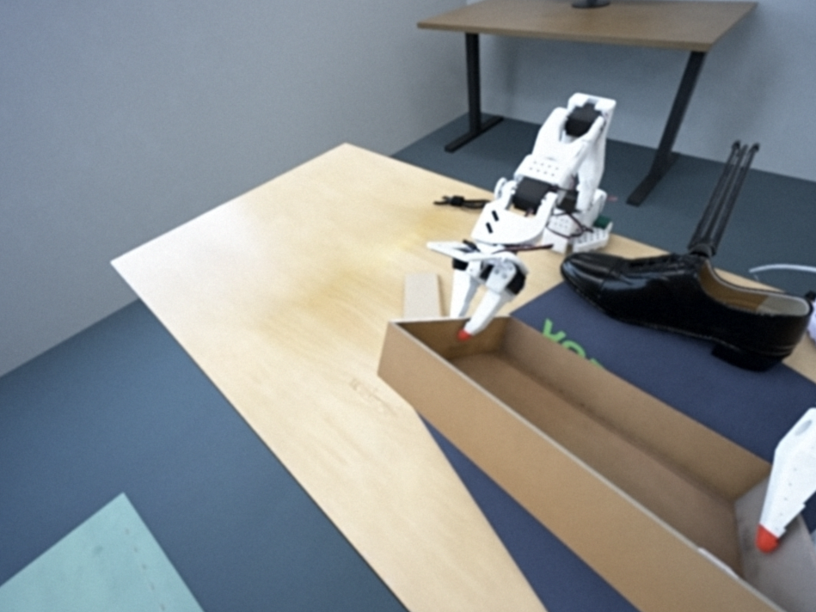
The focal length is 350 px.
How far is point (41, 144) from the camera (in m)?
1.309
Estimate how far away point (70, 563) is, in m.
1.009
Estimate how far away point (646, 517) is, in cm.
18.0
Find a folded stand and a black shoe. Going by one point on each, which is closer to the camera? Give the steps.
Folded stand: at (697, 246), depth: about 51.5 cm
Black shoe: at (639, 296), depth: about 44.5 cm
Depths: 44.5 < 51.5
Closer to the camera: black shoe
